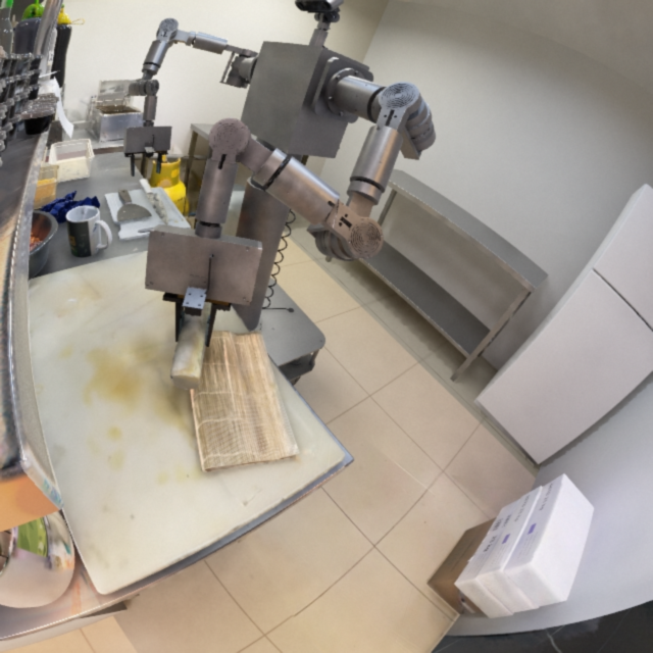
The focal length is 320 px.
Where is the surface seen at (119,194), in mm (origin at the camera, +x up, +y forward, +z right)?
(398, 779, -622)

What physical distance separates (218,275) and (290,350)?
0.912 metres

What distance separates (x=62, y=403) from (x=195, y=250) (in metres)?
0.301

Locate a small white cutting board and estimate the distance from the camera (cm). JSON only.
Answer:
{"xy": [134, 227], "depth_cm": 71.7}

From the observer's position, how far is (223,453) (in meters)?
0.388

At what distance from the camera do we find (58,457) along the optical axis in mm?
298

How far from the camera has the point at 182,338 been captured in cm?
42.4

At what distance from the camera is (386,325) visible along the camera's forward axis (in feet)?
7.725

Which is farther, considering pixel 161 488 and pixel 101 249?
pixel 101 249

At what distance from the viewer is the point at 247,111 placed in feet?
2.628

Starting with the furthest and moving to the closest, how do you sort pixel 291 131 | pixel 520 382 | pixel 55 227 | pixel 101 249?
pixel 520 382 → pixel 291 131 → pixel 101 249 → pixel 55 227

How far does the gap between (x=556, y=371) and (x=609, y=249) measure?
75.1 cm

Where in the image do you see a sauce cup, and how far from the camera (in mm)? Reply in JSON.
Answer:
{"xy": [41, 124], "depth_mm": 211}

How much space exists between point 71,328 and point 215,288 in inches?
11.81

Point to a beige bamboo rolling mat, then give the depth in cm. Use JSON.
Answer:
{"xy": [237, 395], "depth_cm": 46.5}

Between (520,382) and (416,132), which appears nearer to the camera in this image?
(416,132)

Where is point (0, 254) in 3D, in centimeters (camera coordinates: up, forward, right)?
(3.5, 9.6, -15.6)

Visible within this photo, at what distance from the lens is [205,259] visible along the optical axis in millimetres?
393

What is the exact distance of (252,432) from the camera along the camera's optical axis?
432 mm

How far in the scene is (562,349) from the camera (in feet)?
4.811
